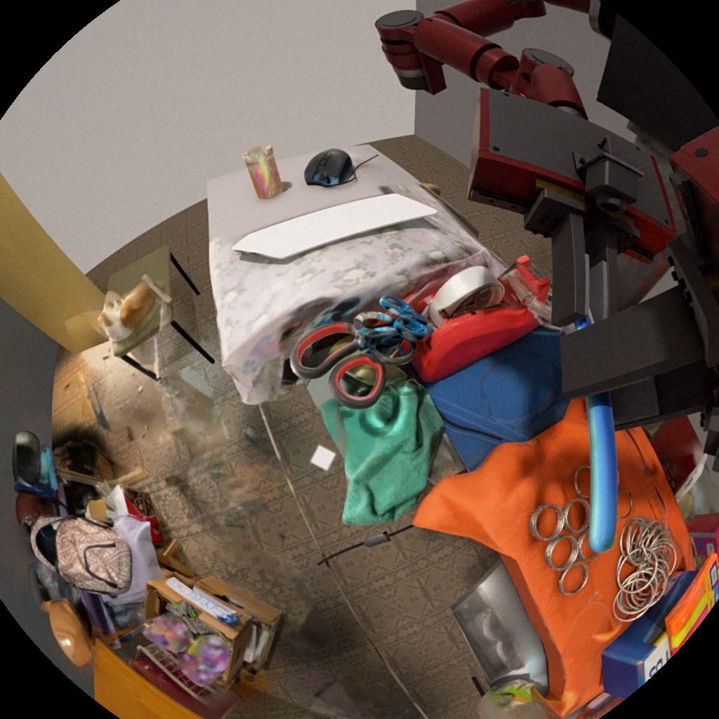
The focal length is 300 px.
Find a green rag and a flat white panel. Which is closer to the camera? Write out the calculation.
Green rag: pixel (398, 421), depth ≈ 28.5 cm
Flat white panel: pixel (325, 222), depth ≈ 32.6 cm
Depths: 28.5 < 32.6
Closer to the camera: green rag
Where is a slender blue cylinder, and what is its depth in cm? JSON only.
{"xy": [599, 409], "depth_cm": 9.6}
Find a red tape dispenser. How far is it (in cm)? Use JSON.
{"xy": [472, 315], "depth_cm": 27.5}
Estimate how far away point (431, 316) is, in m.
0.300
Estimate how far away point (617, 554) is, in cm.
18.2
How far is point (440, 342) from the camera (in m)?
0.277
